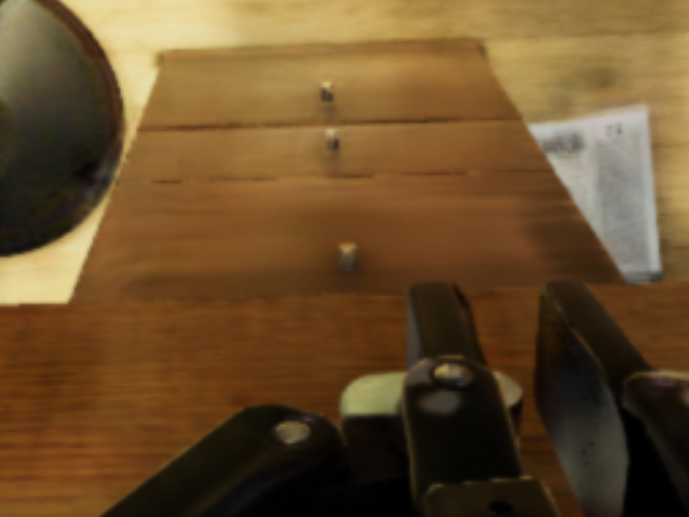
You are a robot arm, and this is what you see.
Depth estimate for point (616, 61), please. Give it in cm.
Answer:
~121.5 centimeters
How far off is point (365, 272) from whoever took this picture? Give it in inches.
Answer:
~26.9 inches
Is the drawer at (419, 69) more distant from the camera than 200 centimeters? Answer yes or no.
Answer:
no
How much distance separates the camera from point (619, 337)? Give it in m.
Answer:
~0.146 meters
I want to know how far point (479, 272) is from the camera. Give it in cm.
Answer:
~68.2 centimeters
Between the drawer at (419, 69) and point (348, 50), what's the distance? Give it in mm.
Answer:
~108 millimeters
